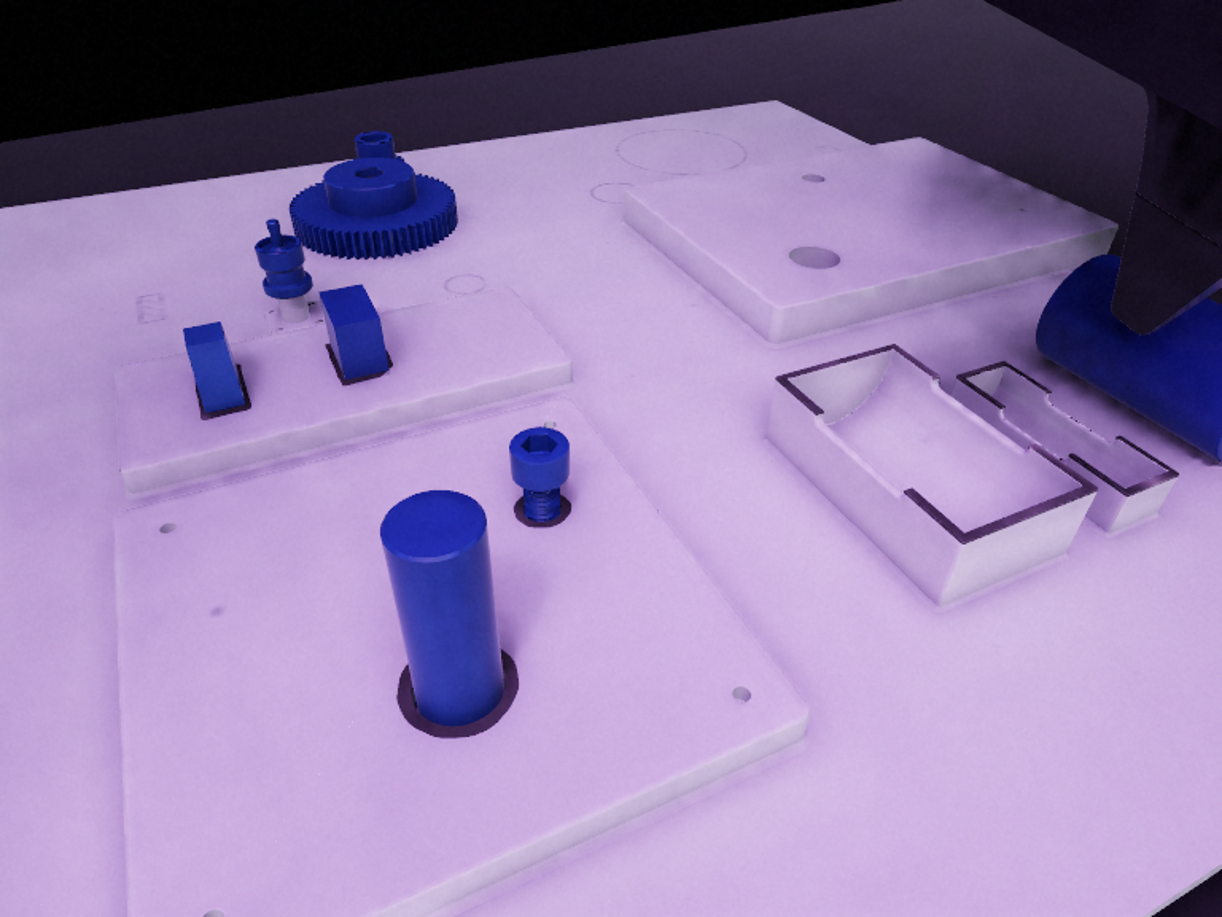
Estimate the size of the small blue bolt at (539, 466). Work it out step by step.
True size ≈ 2.1 cm
Endpoints: (539, 426), (539, 521)
Size in the image = 521 − 426 = 95 px
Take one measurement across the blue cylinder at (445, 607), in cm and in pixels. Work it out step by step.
True size ≈ 1.5 cm
Endpoints: (398, 613), (494, 602)
Size in the image = √((494 − 398)² + (613 − 602)²) = 97 px
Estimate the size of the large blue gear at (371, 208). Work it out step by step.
True size ≈ 6.3 cm
Endpoints: (288, 208), (456, 208)
Size in the image = 456 − 288 = 168 px
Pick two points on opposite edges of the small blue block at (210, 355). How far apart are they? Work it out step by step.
True size ≈ 2.2 cm
Endpoints: (201, 325), (226, 408)
Size in the image = √((226 − 201)² + (408 − 325)²) = 87 px
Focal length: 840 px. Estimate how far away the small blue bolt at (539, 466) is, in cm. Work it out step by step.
Depth = focal length × true size / size in the image = 840 × 2.1 / 95 = 18.6 cm
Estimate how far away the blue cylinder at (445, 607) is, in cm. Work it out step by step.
Depth = focal length × true size / size in the image = 840 × 1.5 / 97 = 13.0 cm
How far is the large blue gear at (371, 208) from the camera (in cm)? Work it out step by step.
Depth = focal length × true size / size in the image = 840 × 6.3 / 168 = 31.5 cm
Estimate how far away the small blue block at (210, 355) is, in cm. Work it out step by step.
Depth = focal length × true size / size in the image = 840 × 2.2 / 87 = 21.2 cm
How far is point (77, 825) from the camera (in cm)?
14.0
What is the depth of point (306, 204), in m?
0.32
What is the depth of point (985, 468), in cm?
20.2
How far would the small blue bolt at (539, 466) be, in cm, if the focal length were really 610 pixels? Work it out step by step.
Depth = focal length × true size / size in the image = 610 × 2.1 / 95 = 13.5 cm
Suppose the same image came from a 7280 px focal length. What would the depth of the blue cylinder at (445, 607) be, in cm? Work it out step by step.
Depth = focal length × true size / size in the image = 7280 × 1.5 / 97 = 112.6 cm
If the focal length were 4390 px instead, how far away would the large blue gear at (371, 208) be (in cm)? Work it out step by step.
Depth = focal length × true size / size in the image = 4390 × 6.3 / 168 = 164.6 cm
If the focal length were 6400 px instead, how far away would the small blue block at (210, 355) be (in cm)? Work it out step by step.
Depth = focal length × true size / size in the image = 6400 × 2.2 / 87 = 161.8 cm
